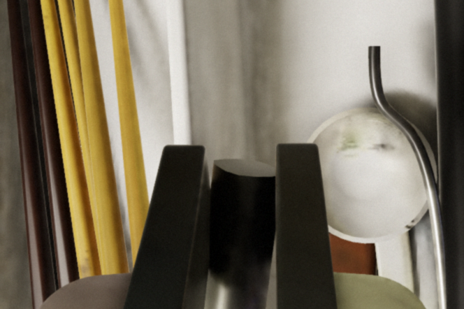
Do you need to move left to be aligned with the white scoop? nope
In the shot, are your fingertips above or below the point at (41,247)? above
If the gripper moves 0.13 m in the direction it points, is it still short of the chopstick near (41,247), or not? nope
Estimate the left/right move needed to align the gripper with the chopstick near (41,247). left: 0.07 m
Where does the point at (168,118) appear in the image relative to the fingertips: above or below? above
